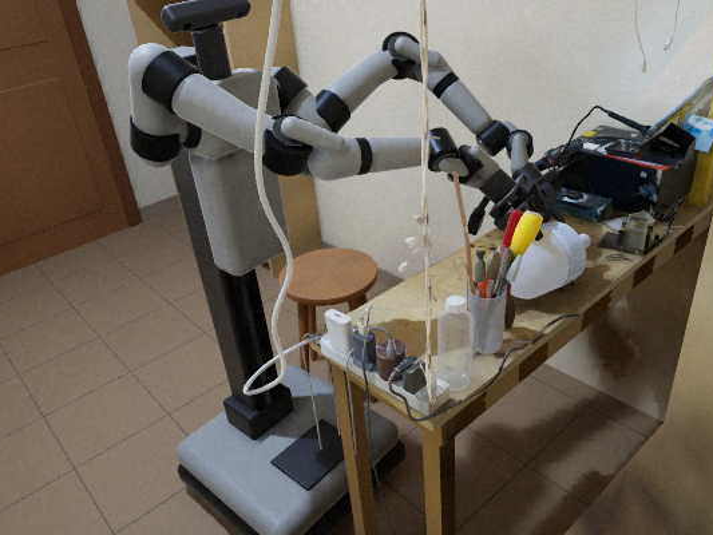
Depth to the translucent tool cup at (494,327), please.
approximately 3.3 feet
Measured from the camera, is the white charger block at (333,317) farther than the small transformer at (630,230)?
no
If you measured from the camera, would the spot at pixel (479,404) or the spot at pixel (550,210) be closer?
the spot at pixel (479,404)
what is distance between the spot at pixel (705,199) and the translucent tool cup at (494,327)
approximately 2.6 feet
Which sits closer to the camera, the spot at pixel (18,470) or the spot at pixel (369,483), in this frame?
the spot at pixel (369,483)
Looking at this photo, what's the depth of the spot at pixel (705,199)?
approximately 4.7 feet
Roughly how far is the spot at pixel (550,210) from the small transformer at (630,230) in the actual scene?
approximately 0.6 feet
